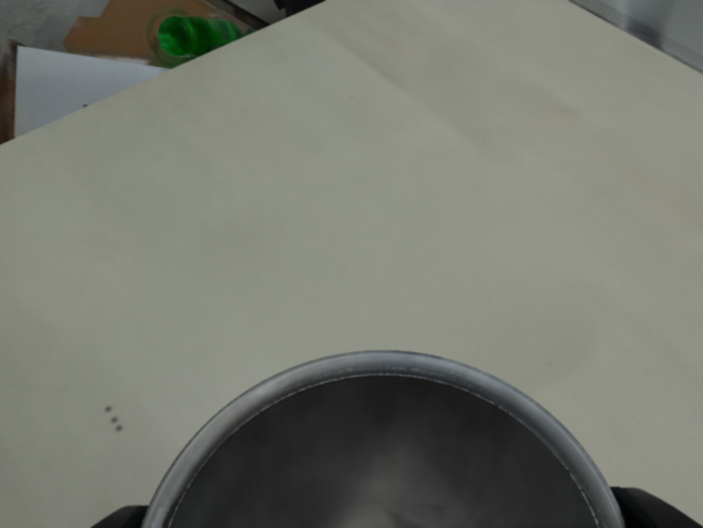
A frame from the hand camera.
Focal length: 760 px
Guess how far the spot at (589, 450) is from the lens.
The depth is 0.398 m.
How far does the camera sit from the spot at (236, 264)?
It's roughly 0.492 m from the lens.
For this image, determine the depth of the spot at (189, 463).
Depth: 0.116 m.
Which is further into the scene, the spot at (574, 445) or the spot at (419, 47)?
The spot at (419, 47) is the more distant one.
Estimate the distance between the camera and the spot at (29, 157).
The spot at (29, 157) sits about 0.567 m away.
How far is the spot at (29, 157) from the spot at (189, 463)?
0.510 m or so.
